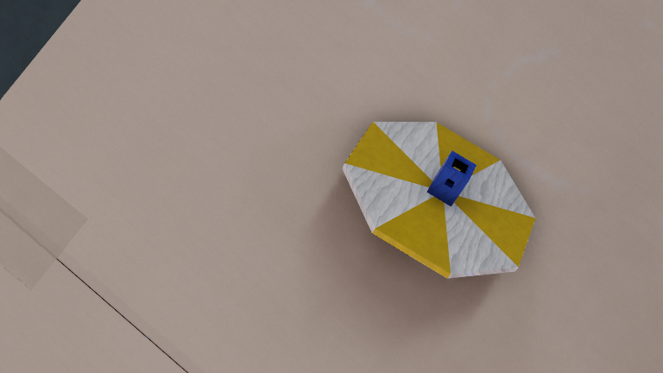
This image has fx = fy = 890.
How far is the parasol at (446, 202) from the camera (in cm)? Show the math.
Actual size ≈ 10.4 cm
Edges: (354, 147), (524, 249)
Size in the image = √((524 - 354)² + (249 - 147)²) = 198 px
Depth = focal length · actual size / size in the image = 890 · 10.4 / 198 = 46.7 cm
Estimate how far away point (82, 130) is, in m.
0.508
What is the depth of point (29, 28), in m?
1.312
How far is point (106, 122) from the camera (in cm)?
50.9
